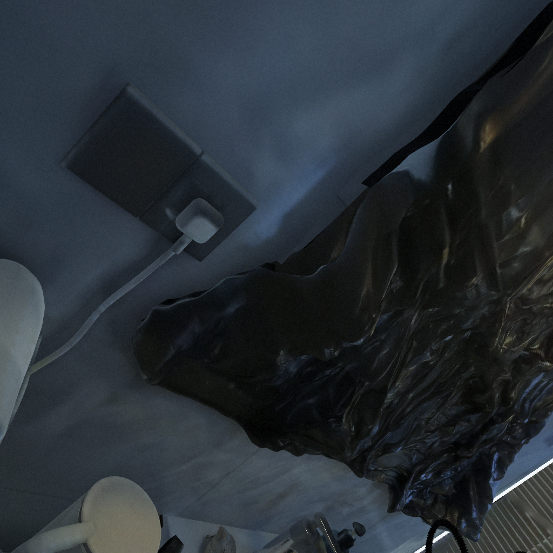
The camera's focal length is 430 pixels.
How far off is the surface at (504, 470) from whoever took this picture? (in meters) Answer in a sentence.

Looking through the camera, the surface at (504, 470) is about 1.090m away.

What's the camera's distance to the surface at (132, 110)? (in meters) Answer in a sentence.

Along the camera's viewing axis, the surface at (132, 110) is 0.371m out.

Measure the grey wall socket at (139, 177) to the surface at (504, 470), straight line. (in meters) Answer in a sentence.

The 3D distance between the grey wall socket at (139, 177) and the surface at (504, 470) comes to 1.146m.

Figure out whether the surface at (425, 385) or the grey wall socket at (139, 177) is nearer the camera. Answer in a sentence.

Measured from the camera, the closer of the grey wall socket at (139, 177) and the surface at (425, 385) is the grey wall socket at (139, 177).

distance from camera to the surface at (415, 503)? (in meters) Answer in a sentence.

Relative to the camera, the surface at (415, 503) sits at a depth of 1.059m.

